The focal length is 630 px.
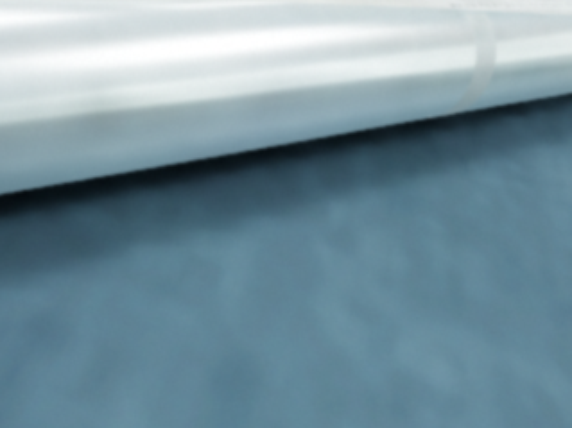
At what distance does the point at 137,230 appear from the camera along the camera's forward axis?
135 millimetres

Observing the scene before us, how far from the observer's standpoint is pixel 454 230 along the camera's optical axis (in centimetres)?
17.9

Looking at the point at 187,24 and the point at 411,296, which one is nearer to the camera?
the point at 187,24

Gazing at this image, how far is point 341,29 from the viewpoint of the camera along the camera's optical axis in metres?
0.156

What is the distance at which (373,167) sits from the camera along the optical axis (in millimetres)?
185

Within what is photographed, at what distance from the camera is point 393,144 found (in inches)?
7.79

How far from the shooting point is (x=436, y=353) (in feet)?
0.472

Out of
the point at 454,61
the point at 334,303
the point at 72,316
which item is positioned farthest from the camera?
the point at 454,61

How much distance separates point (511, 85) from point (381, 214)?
0.249 ft

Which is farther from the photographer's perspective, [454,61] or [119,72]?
[454,61]

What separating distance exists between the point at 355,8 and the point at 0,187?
0.321ft

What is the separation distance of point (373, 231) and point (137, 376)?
0.253ft

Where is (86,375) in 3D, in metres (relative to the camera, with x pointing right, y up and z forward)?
(-0.035, -0.028, 0.108)

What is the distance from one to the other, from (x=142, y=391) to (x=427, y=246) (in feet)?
0.294

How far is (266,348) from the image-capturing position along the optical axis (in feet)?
0.416

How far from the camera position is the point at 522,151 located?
0.227 m

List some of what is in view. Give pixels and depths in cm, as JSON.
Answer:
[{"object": "shiny silvery roll", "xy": [183, 72], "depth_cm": 12.6}]

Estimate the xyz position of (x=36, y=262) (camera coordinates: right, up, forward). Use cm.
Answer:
(-4.8, -0.9, 12.0)
